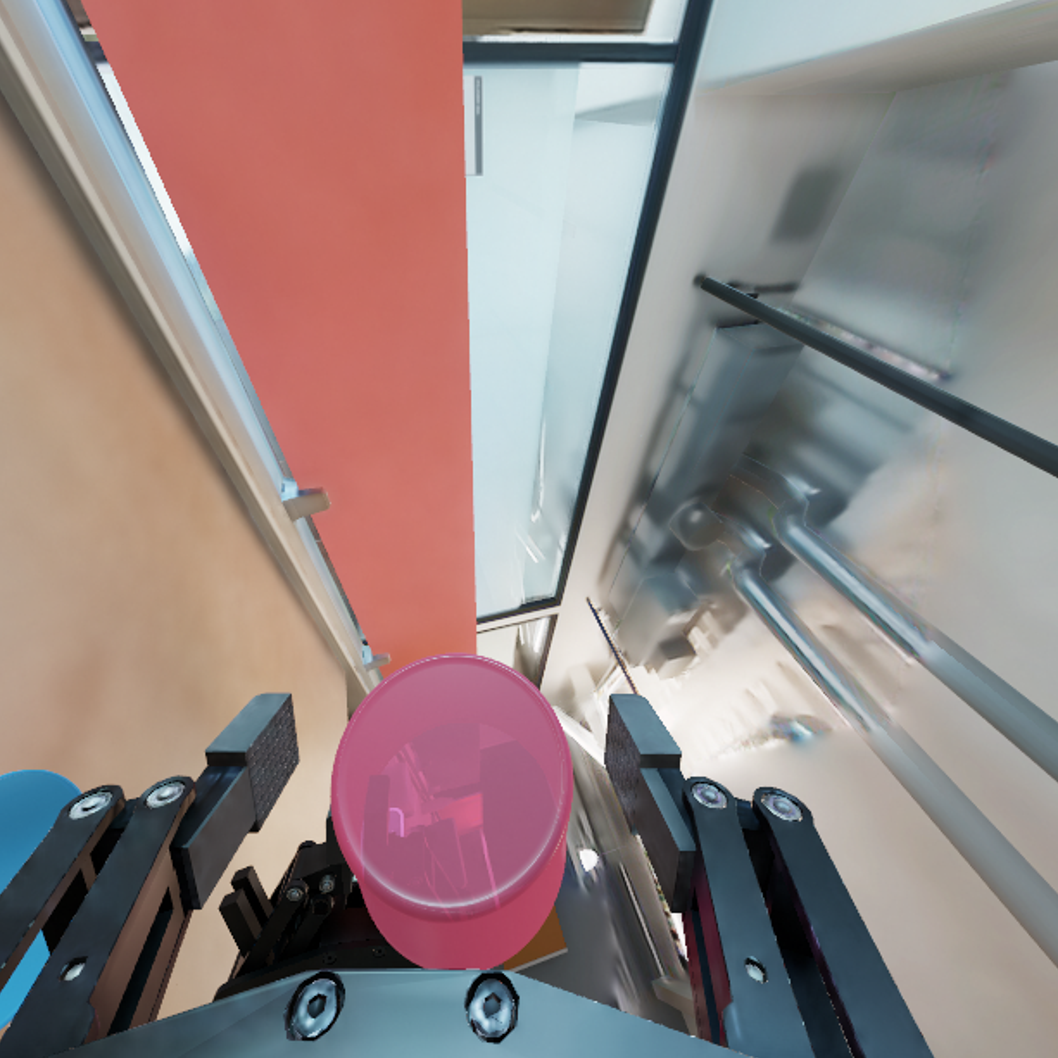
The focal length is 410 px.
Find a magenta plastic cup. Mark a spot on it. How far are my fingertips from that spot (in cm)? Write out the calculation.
Where the fingertips would meet: at (448, 741), depth ≈ 9.0 cm
Magenta plastic cup: at (466, 803), depth ≈ 8.9 cm
Forward = object depth - fingertip depth = 8.9 - 9.0 = -0.1 cm
Right of the fingertips ≈ 0.4 cm
Down from the fingertips ≈ 1.5 cm
Straight-line distance = √(forward² + right² + down²) = √((-0.1)² + 0.4² + 1.5²) = 1.6 cm
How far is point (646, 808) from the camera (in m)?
0.070
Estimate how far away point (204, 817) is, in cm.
6.3
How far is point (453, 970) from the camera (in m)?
0.040
